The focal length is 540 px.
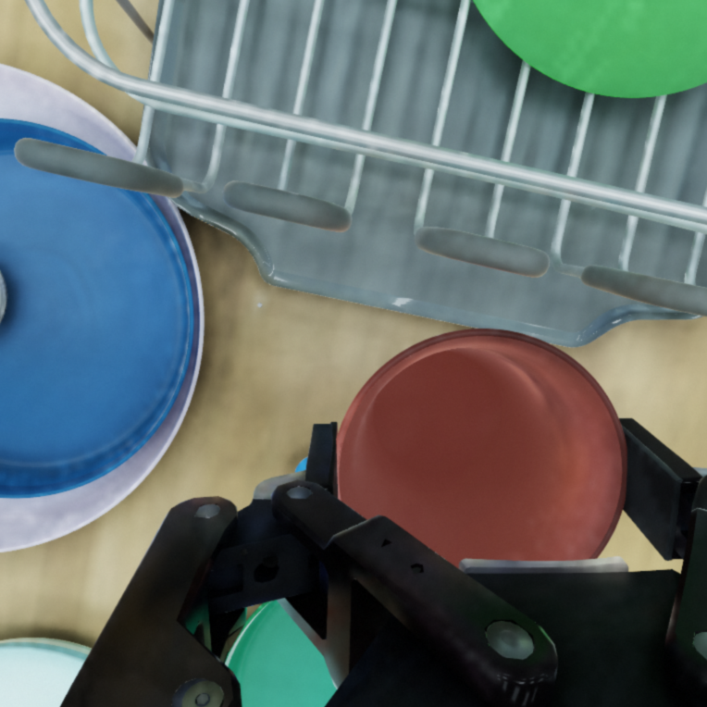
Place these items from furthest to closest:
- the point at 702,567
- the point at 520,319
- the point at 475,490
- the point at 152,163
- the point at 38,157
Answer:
the point at 520,319, the point at 152,163, the point at 475,490, the point at 38,157, the point at 702,567

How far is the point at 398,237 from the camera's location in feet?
0.872

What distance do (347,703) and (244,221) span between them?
9.03 inches

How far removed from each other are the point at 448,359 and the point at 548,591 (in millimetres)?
140

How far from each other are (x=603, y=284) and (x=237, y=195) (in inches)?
4.68

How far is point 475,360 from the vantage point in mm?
221

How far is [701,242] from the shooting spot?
0.232 m

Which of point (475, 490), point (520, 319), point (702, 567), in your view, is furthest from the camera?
point (520, 319)

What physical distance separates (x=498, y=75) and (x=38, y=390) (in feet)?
0.925

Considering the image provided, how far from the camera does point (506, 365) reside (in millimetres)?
187

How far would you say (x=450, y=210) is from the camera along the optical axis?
26.4 cm

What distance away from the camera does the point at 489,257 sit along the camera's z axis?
0.479 feet

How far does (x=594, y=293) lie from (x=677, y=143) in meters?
0.080

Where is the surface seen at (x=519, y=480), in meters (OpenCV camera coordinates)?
(0.060, 0.046, 0.193)

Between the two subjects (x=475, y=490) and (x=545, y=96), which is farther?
(x=545, y=96)

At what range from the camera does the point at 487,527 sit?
0.183 m

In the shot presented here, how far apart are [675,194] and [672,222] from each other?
80 millimetres

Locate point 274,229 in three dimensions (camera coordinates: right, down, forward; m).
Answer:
(-0.039, -0.061, 0.265)

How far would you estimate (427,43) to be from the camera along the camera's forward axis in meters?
0.252

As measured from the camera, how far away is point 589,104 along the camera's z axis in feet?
0.746

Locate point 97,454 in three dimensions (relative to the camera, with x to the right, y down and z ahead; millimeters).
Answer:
(-137, 54, 288)

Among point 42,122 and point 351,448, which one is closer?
point 351,448

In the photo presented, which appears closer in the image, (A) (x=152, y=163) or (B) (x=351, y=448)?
(B) (x=351, y=448)
